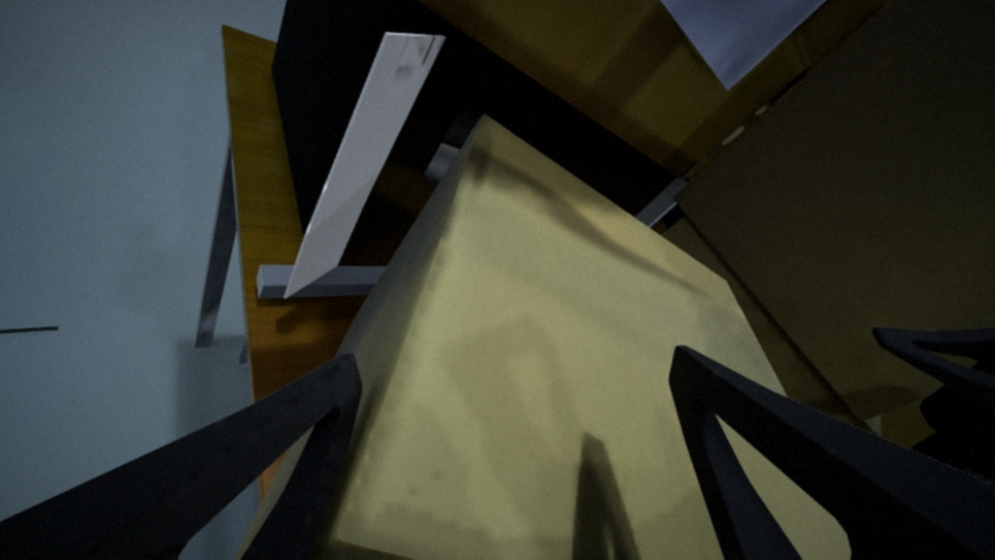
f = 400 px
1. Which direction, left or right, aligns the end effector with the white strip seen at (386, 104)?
left
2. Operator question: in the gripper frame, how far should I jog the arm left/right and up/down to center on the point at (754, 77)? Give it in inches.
right by 8.8, then up by 2.4
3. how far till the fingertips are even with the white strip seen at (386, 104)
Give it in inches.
7.8
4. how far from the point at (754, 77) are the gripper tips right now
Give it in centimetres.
38.9
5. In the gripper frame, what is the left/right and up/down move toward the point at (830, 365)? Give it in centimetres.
right by 26.7, then down by 15.4
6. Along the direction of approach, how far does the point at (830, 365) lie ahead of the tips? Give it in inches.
6.5
